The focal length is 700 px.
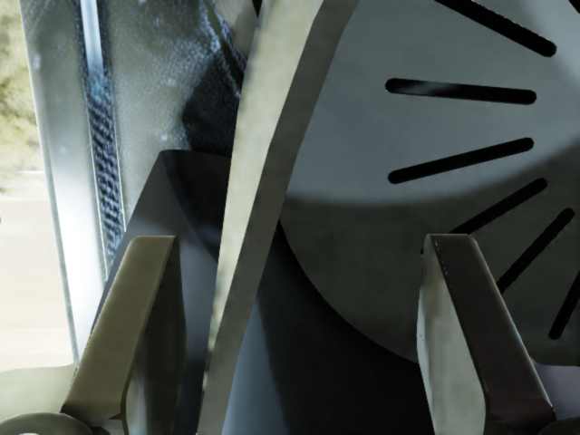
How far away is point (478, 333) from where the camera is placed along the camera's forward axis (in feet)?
0.252

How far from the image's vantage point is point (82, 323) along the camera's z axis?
243mm

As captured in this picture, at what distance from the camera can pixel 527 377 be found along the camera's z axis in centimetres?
7.0

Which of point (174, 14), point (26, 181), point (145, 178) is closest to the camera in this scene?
point (174, 14)

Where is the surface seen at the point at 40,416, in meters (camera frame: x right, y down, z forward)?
(-0.022, 0.018, 0.063)

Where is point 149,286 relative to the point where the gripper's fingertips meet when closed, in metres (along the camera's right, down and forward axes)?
(-0.019, -0.003, -0.020)

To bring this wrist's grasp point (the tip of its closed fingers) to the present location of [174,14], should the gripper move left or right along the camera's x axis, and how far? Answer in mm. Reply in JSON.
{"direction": "left", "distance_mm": 36}

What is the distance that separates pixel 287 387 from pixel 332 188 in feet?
0.189

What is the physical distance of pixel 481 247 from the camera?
0.201 m

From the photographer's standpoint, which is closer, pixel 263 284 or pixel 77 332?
pixel 263 284

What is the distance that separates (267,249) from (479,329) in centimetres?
2.9

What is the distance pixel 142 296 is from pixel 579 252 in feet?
0.514

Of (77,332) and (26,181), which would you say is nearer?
(77,332)

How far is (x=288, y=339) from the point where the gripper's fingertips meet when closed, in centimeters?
7.9

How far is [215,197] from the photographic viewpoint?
0.226m

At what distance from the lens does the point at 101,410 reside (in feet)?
0.222

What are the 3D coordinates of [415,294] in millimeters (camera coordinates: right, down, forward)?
(37, 23, 206)

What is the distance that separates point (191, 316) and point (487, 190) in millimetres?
88

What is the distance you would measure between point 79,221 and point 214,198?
0.044m

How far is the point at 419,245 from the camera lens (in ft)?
0.656

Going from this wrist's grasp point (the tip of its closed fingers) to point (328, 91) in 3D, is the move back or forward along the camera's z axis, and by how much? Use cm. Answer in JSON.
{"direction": "forward", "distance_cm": 7.5}

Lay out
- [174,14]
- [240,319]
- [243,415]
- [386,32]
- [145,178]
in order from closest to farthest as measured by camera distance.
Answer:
1. [240,319]
2. [243,415]
3. [386,32]
4. [174,14]
5. [145,178]

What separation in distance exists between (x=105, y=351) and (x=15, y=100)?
0.219 metres

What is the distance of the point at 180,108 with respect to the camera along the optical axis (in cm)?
21.8

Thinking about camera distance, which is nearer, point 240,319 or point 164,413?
point 240,319

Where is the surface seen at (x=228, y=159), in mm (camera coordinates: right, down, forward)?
(-19, -18, 223)

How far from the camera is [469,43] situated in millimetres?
177
